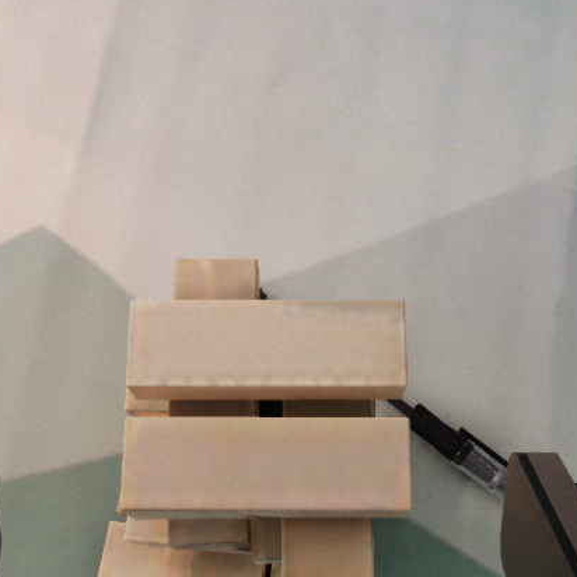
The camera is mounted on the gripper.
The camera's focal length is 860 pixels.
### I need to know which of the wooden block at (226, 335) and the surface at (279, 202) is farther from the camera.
Between the surface at (279, 202) and the wooden block at (226, 335), the one that lies farther from the camera is the surface at (279, 202).

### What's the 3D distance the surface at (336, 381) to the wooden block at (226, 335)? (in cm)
The vector from the surface at (336, 381) to the wooden block at (226, 335) has a length of 3.2 cm.

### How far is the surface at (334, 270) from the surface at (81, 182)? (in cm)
Measured point to point, the surface at (334, 270) and the surface at (81, 182) are 11.7 cm apart.

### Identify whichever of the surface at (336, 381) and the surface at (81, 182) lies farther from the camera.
Comparing how far the surface at (336, 381) and the surface at (81, 182) are from the camera, the farther is the surface at (81, 182).

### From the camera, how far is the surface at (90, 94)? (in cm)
The camera is separated from the surface at (90, 94) by 40.1 cm.

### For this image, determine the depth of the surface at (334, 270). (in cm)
The distance from the camera to the surface at (334, 270) comes out to 36.8 cm.

